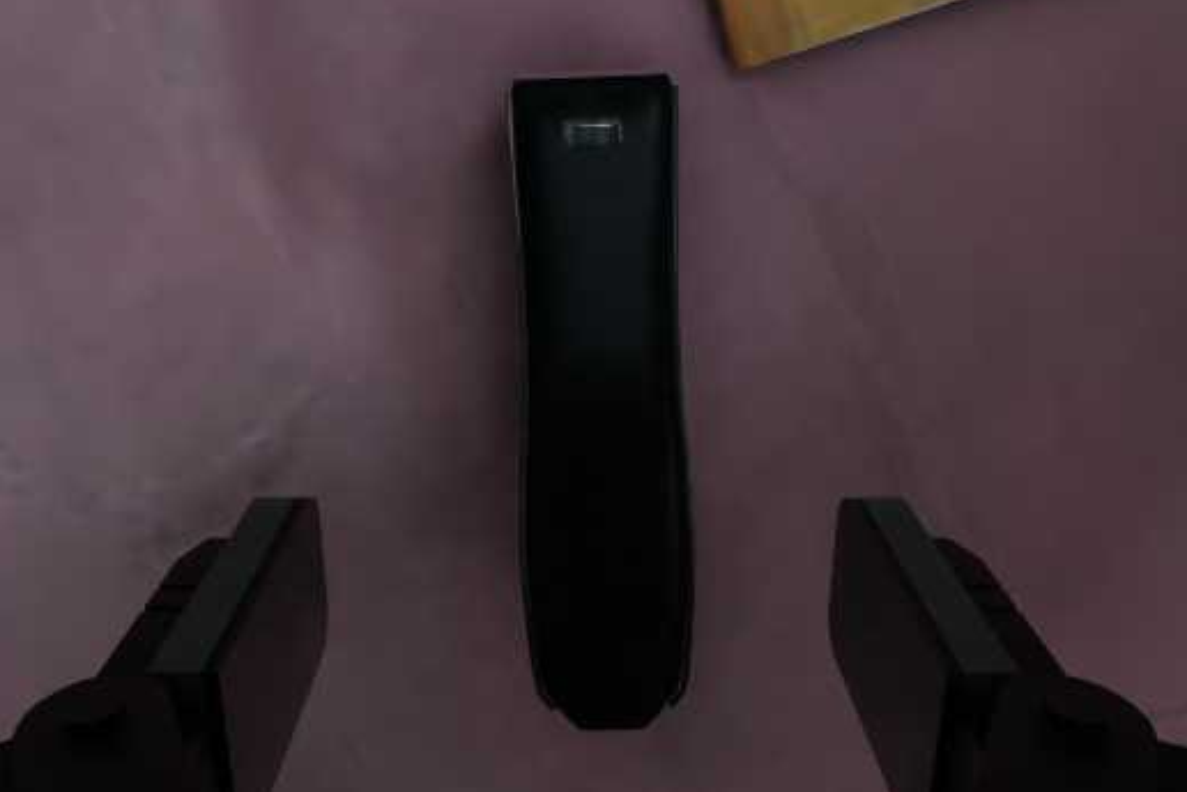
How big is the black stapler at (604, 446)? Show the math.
Actual size ≈ 12.0 cm
Edge pixels: (592, 69), (613, 729)
Size in pixels = sqrt((613 - 592)^2 + (729 - 69)^2) = 660 px
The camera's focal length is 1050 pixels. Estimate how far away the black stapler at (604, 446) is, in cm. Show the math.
Depth = focal length * actual size / size in pixels = 1050 * 12.0 / 660 = 19.1 cm
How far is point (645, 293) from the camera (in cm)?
18.0
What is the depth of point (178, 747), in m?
0.083
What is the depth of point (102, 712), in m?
0.085
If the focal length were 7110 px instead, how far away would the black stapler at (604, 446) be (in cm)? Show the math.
Depth = focal length * actual size / size in pixels = 7110 * 12.0 / 660 = 129.3 cm
